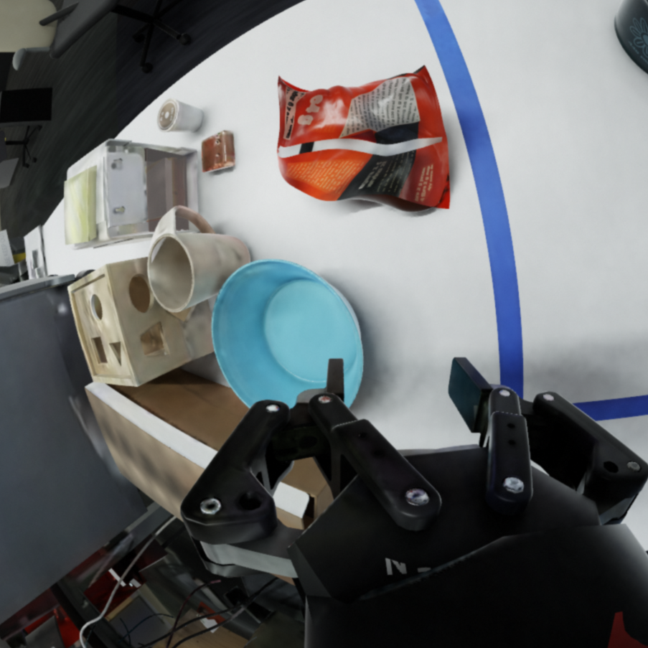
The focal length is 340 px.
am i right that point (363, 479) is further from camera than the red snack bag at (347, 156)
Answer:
No
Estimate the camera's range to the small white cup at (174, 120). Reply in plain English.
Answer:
The camera sees the small white cup at (174, 120) at a depth of 33.7 cm.
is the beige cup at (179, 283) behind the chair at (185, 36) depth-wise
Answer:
No
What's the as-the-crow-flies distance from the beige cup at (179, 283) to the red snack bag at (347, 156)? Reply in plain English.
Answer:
Straight-line distance, the beige cup at (179, 283) to the red snack bag at (347, 156): 24.0 cm.
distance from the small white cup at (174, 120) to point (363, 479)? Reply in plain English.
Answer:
A straight line from the small white cup at (174, 120) to point (363, 479) would be 43.4 cm long.
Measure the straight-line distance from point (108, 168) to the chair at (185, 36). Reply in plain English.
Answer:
A straight line from point (108, 168) to the chair at (185, 36) would be 158.1 cm long.
